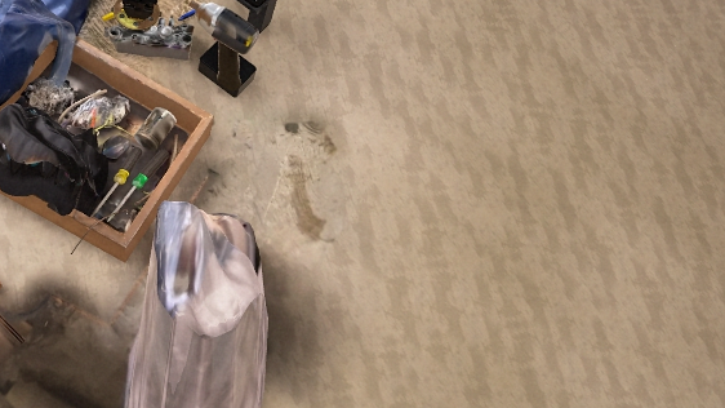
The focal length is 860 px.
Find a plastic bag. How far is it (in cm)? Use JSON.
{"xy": [187, 287], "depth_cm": 158.4}
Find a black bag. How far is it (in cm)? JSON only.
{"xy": [59, 159], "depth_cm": 163.4}
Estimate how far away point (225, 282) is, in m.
1.62
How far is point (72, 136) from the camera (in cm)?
174.2
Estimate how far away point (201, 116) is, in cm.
184.5
